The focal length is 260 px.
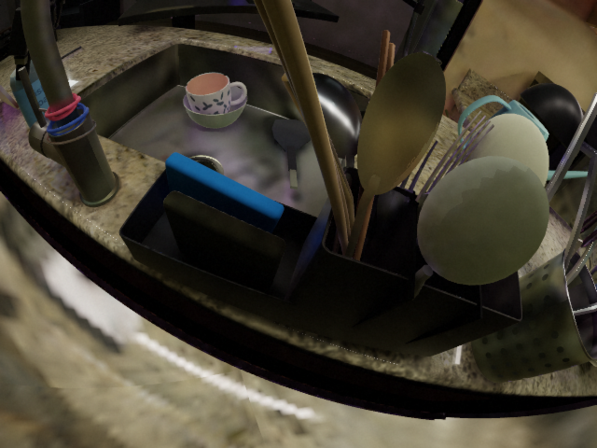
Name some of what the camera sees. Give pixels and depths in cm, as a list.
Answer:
- serving spoon (417, 83): 11.9 cm
- patterned mug (206, 95): 46.1 cm

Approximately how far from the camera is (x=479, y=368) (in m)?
0.211

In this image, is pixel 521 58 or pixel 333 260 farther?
pixel 521 58

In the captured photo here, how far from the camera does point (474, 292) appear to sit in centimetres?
13.4

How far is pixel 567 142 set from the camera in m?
0.122

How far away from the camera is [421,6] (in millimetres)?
520

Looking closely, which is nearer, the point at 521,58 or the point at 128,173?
the point at 128,173

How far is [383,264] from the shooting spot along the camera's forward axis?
169mm

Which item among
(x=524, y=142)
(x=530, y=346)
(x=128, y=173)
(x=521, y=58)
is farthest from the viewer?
(x=521, y=58)

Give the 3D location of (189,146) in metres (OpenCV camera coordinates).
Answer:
(-0.234, -0.168, 0.507)

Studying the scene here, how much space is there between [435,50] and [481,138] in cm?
91.8

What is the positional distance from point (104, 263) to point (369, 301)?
0.492 metres

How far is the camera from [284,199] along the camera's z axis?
0.480 metres

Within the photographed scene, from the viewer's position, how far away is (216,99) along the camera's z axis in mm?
481

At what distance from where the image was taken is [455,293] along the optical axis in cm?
15.3

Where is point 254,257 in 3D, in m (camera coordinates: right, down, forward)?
(-0.028, 0.021, 0.162)

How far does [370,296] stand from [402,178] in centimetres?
7.3

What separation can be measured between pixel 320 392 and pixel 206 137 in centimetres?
91.7
